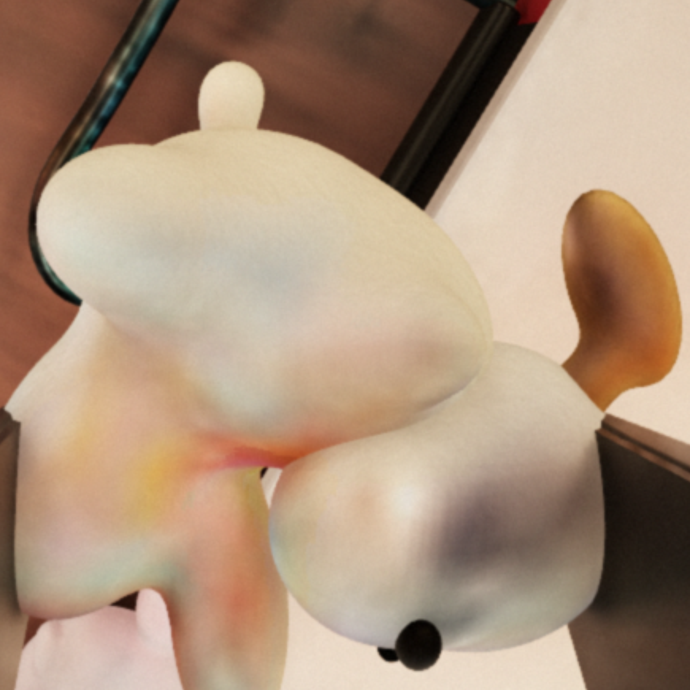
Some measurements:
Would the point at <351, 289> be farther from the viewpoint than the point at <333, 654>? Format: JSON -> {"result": false}
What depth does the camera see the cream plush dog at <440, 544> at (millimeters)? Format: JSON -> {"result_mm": 100}
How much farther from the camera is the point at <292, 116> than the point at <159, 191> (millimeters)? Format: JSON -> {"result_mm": 188}
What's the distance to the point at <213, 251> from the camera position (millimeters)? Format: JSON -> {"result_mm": 92}
